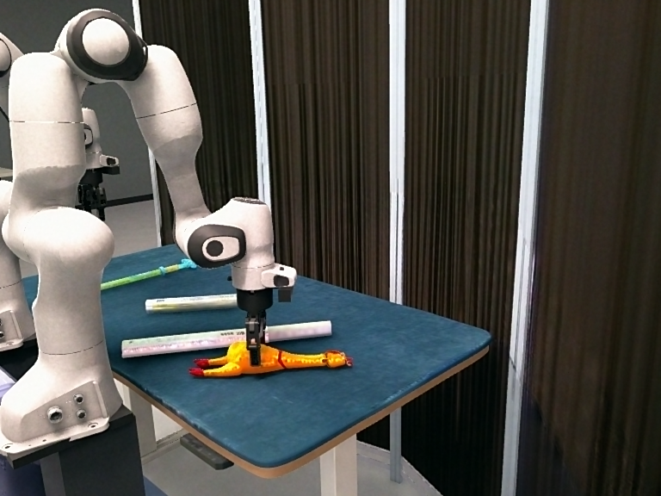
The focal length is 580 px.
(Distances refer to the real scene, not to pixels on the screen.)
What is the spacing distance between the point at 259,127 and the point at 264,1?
0.395 metres

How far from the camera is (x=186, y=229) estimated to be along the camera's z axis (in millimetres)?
1123

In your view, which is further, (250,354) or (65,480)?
(250,354)

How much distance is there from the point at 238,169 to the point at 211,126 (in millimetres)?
209

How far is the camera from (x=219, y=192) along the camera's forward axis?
2424mm

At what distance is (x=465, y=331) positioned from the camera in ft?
4.629

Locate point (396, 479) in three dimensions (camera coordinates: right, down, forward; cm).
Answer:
(22.6, 79.4, 199.3)

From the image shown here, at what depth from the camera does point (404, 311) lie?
1554 millimetres

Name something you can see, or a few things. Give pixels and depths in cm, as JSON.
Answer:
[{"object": "shiny silvery roll", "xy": [150, 304], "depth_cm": 157.3}, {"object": "long white tube", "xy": [139, 350], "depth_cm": 130.9}, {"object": "yellow rubber chicken", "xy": [273, 360], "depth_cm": 121.2}]

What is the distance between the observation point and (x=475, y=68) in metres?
1.368

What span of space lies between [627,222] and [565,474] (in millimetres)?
604

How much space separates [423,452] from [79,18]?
1530 mm

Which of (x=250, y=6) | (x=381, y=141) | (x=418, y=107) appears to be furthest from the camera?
(x=250, y=6)

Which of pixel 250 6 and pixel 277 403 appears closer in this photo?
pixel 277 403

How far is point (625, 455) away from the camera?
3.907 feet

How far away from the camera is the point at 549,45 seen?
1158 millimetres

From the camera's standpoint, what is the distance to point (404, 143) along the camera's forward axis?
1685 mm

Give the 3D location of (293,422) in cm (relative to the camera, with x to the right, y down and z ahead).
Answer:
(-6.7, 31.3, 104.3)
